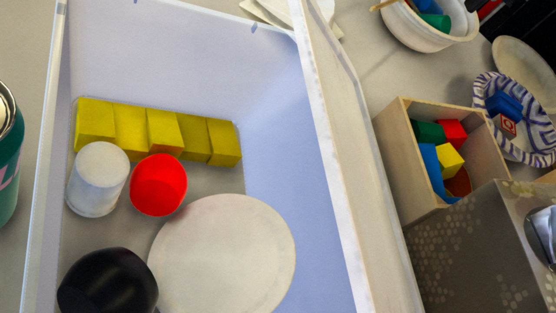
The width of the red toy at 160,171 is 4.4 cm.
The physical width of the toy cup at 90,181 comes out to 3.7 cm.
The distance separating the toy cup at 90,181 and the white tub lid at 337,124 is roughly 19.3 cm.
